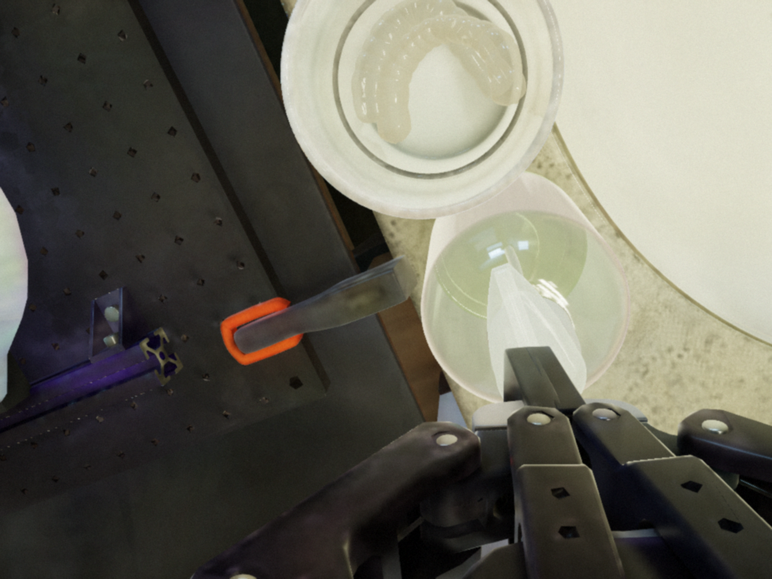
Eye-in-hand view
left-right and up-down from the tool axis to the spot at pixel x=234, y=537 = 0.136 meters left and 0.201 meters down
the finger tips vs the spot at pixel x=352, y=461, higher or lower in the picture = Higher
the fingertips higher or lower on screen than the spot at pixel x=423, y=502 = Higher
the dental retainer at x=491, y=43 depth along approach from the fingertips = 0.115 meters
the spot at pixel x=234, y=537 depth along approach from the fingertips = 0.193 meters
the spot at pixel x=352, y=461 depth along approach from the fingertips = 0.184 meters
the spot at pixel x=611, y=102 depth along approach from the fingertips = 0.259 meters
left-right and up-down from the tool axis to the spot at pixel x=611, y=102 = 0.099 meters right and 0.067 meters up
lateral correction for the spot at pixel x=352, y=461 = Left
